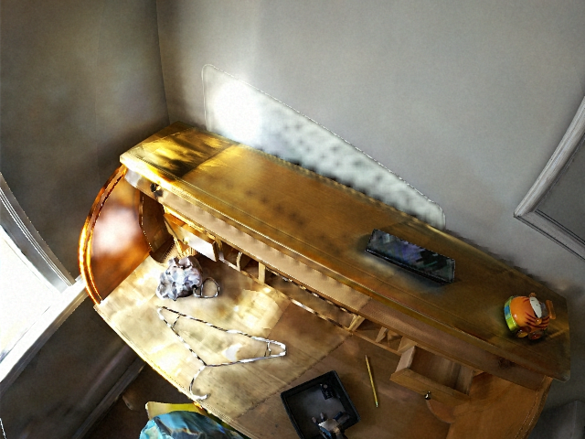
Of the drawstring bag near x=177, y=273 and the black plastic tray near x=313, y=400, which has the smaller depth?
The black plastic tray.
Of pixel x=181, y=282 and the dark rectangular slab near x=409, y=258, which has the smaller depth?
The dark rectangular slab near x=409, y=258.
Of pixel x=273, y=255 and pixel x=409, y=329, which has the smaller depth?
Pixel x=409, y=329.
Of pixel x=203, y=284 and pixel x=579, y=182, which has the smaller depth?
Pixel x=579, y=182.
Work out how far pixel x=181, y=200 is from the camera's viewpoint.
~62.6 cm.
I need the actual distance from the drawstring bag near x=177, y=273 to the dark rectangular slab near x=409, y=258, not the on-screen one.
~66.2 cm.
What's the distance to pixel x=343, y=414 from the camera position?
~62.9 cm.
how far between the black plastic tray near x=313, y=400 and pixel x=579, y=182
~84.1 cm.
